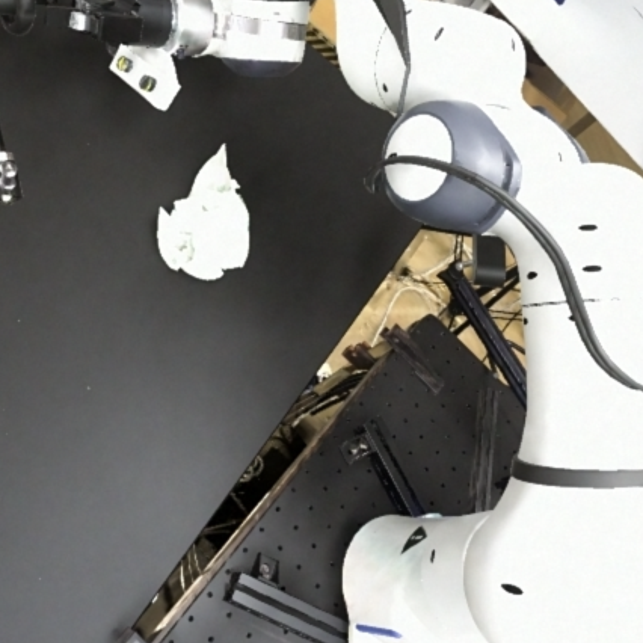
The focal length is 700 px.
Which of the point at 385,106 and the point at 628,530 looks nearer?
the point at 628,530

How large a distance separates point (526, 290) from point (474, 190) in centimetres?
8.7

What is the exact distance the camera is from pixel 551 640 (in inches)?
17.97

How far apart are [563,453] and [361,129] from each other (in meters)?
0.774

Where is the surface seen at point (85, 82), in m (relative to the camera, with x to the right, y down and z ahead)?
(-0.340, -0.345, 0.961)

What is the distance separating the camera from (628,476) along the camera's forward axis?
1.573ft

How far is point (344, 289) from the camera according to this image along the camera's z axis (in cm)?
101.6

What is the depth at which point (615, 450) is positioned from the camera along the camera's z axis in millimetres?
486

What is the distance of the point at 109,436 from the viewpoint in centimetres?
80.7

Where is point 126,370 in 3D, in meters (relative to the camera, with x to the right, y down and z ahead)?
(-0.237, 0.058, 0.842)

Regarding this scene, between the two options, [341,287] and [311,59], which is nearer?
[341,287]

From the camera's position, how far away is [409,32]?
61.0cm

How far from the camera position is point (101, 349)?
33.02 inches

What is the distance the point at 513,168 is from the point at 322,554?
1.730 feet

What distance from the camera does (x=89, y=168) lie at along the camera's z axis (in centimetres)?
91.6

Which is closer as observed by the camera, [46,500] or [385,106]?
[385,106]

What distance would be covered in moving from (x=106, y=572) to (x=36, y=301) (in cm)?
32.0

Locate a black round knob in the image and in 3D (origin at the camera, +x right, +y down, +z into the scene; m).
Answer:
(14, 18), at (-0.346, -0.341, 0.742)
